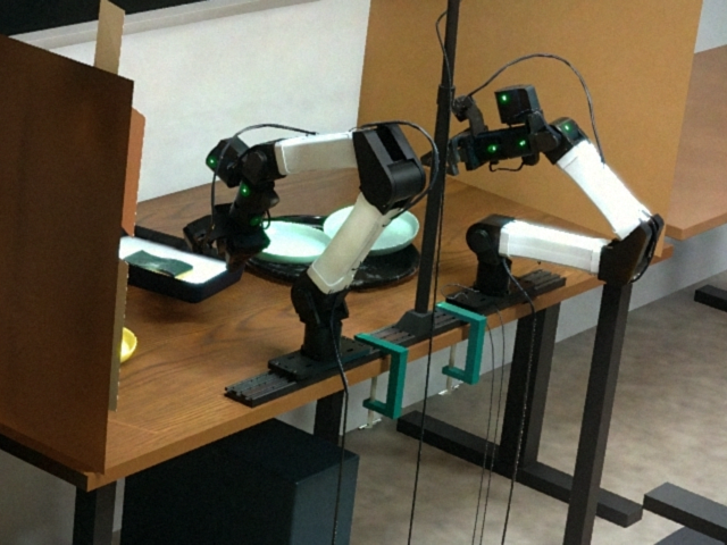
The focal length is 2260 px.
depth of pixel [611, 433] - 5.49 m
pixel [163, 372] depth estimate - 3.69 m
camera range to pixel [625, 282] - 3.95 m
